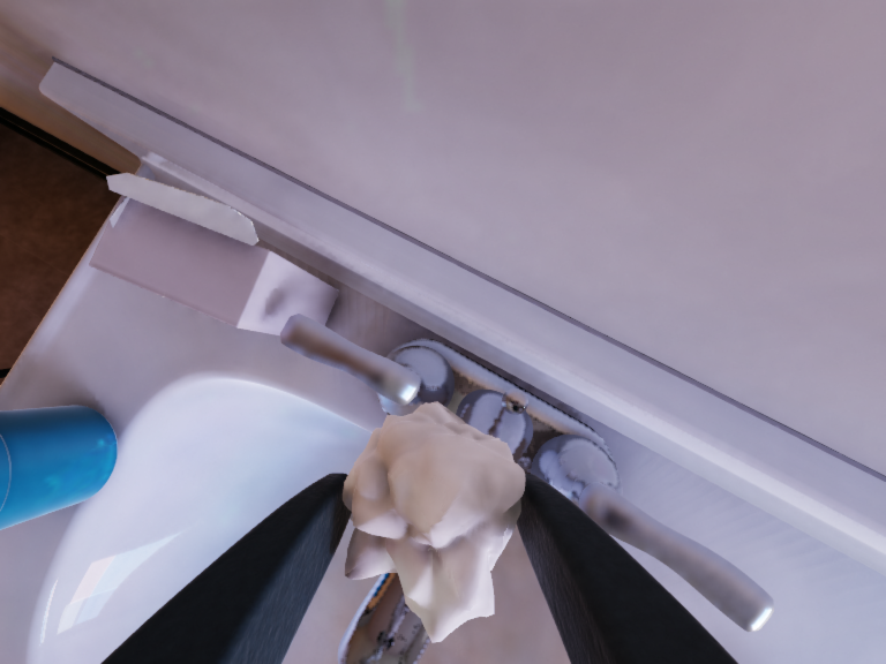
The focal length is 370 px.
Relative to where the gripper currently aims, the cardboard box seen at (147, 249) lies 5.3 inches left and 3.1 inches up.
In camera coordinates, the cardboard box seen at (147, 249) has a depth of 6.8 inches.
